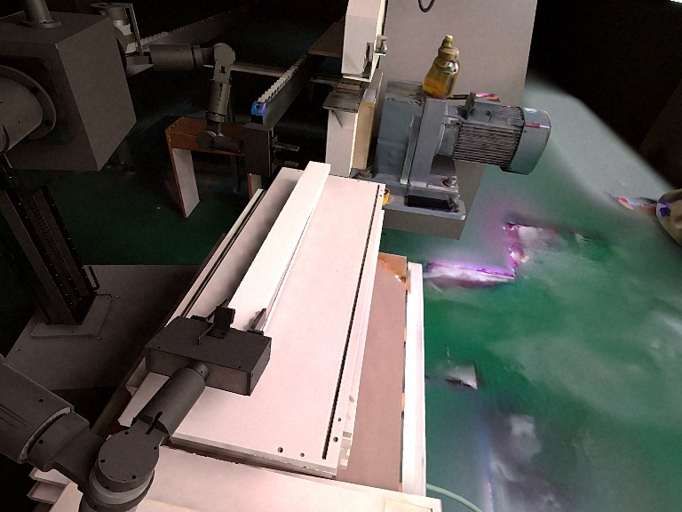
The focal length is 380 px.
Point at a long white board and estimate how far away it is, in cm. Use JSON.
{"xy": [249, 292], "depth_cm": 70.8}
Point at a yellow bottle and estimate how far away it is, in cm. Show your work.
Position in the image: (448, 62)
Endpoints: (429, 68), (457, 76)
Span in pixels = sqrt((457 - 429)**2 + (76 - 68)**2) = 29 px
Real span ~ 10.5 cm
Depth = focal length * real span / span in pixels = 380 * 10.5 / 29 = 137.6 cm
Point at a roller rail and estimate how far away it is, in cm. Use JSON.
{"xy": [286, 85], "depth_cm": 152.8}
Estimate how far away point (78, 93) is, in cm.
74.9
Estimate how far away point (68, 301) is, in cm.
116.3
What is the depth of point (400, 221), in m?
2.395
